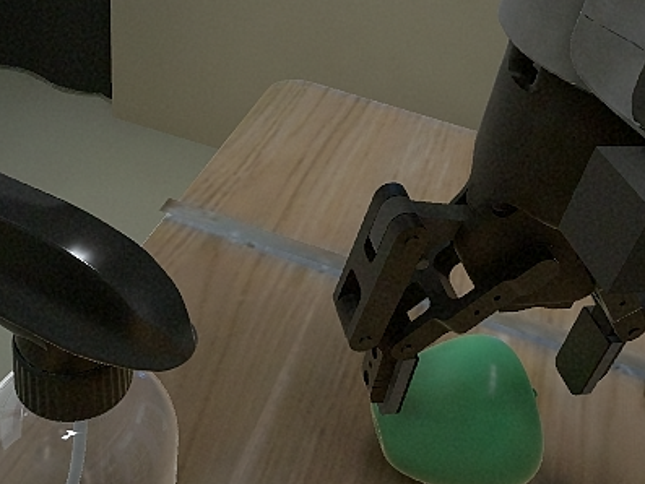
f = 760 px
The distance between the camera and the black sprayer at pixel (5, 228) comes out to 7.1 inches.
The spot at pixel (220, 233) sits 18.5 inches from the camera.
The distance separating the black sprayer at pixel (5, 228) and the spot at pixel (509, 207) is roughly 6.0 inches.
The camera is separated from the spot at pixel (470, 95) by 71.4 inches.
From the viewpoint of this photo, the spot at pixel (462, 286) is 18.5 inches away.
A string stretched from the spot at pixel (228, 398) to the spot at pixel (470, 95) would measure 61.2 inches.
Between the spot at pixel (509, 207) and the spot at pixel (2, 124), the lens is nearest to the spot at pixel (509, 207).
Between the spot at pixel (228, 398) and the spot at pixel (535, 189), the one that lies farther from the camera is the spot at pixel (228, 398).
